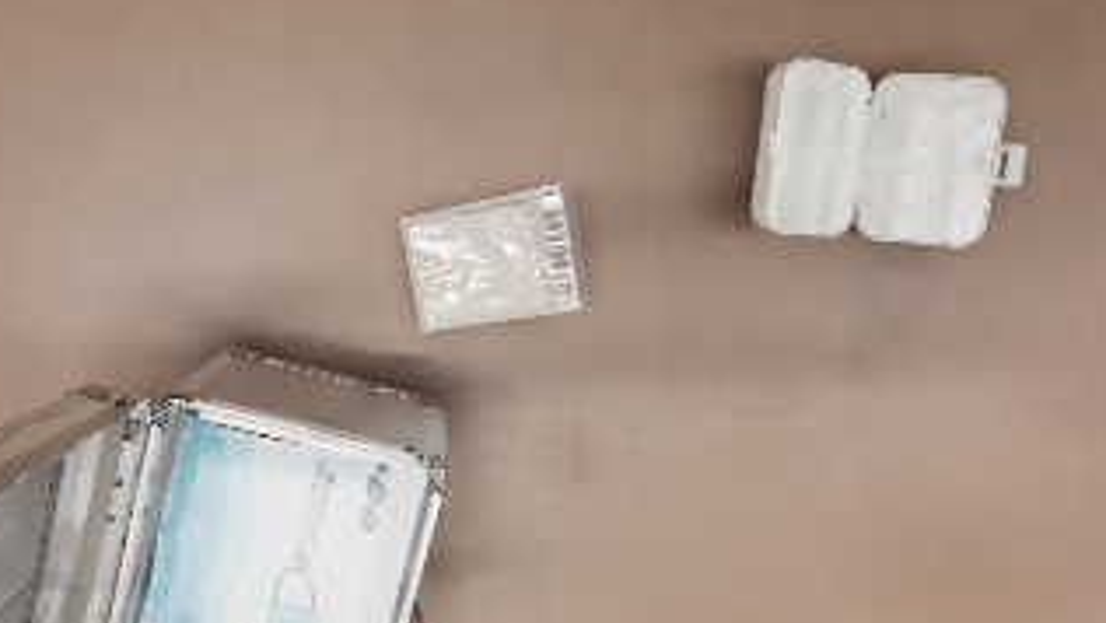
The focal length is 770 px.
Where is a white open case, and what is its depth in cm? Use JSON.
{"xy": [932, 194], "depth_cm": 49.6}
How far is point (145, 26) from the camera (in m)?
0.500
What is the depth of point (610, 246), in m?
0.521
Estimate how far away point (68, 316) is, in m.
0.521
